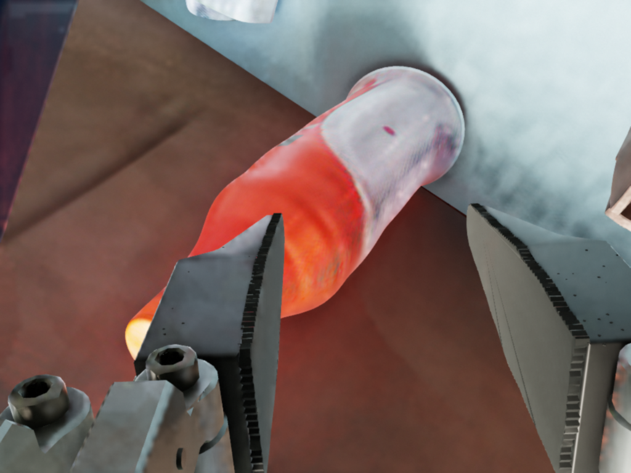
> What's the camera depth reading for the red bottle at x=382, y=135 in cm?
approx. 41.6 centimetres
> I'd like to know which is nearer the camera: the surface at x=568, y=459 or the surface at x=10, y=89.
the surface at x=568, y=459
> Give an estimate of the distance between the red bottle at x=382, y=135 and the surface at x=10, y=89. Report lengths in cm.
approx. 27.2 centimetres
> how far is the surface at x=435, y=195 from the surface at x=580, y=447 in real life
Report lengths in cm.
approx. 46.6 centimetres
